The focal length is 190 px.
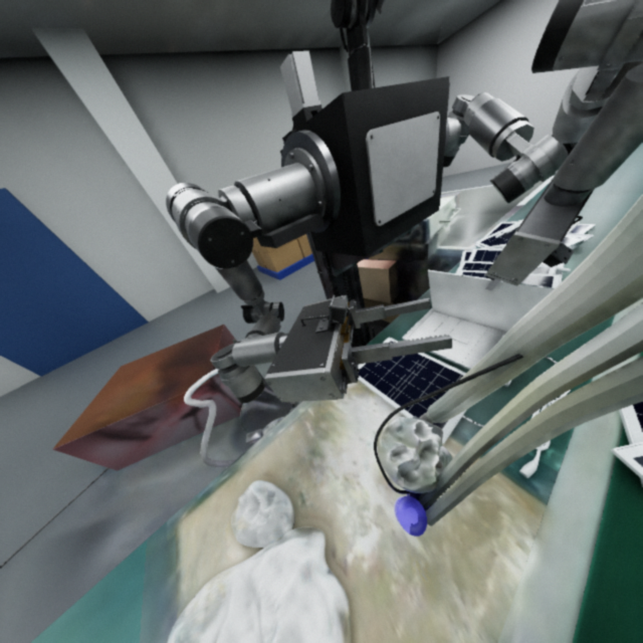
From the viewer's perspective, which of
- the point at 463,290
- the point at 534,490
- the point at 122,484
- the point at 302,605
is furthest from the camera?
the point at 122,484

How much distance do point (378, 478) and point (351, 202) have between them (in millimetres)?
479

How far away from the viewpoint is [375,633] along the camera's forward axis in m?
0.211

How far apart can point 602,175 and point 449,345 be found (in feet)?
0.806

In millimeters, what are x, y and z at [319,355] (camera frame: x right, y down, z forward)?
(-2, 36, 199)

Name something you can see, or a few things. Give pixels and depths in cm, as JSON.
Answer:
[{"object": "rectangular box", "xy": [388, 254], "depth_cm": 93.8}]

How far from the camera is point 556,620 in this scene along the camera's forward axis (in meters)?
0.190

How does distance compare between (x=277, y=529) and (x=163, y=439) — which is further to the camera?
(x=163, y=439)

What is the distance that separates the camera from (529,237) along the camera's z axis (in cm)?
22.3

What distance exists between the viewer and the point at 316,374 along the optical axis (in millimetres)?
179

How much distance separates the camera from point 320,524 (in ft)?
0.948

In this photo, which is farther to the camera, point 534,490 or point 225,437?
point 225,437

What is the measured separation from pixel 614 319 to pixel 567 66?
0.526m

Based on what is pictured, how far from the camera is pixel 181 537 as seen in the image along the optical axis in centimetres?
32.5

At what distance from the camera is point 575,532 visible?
22.4 centimetres

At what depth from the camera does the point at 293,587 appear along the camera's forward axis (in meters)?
0.240

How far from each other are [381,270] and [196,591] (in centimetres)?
120.6

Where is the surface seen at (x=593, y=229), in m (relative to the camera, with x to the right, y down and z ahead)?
(0.974, -0.329, 0.672)
